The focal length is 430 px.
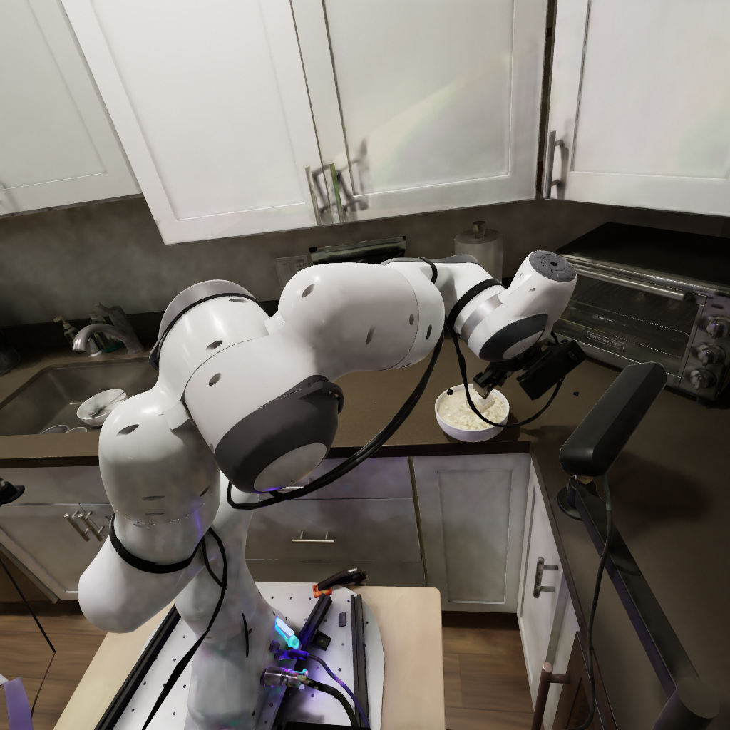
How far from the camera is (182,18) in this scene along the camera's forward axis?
0.844m

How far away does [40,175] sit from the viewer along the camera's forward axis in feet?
3.454

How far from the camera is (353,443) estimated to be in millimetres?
1035

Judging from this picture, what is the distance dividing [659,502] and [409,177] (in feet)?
2.708

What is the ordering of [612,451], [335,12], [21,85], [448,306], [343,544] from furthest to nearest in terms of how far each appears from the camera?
[343,544] → [21,85] → [335,12] → [448,306] → [612,451]

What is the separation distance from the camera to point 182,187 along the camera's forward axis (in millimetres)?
1032

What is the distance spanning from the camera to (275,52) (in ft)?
2.800

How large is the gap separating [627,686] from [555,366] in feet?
1.488

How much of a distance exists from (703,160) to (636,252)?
0.344 m

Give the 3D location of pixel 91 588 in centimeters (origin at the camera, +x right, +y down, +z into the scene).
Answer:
(-31.7, 25.9, 49.8)

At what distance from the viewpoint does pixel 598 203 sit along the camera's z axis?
882 mm

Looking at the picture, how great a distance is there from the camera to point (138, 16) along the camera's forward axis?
84.9 centimetres

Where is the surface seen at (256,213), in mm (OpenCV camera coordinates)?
(-263, -368, 1043)

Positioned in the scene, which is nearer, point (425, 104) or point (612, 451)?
point (612, 451)

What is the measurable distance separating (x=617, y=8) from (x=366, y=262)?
74.7 centimetres

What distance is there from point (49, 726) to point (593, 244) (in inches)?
90.65

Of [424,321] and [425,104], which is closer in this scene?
[424,321]

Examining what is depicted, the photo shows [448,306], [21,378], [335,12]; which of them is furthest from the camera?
[21,378]

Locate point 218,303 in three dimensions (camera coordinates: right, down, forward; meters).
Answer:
(-0.134, -0.057, 0.394)

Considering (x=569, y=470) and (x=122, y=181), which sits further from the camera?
(x=122, y=181)

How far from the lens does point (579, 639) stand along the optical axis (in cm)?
72.9

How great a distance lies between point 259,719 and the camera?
0.678 metres

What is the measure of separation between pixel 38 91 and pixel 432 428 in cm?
116.6
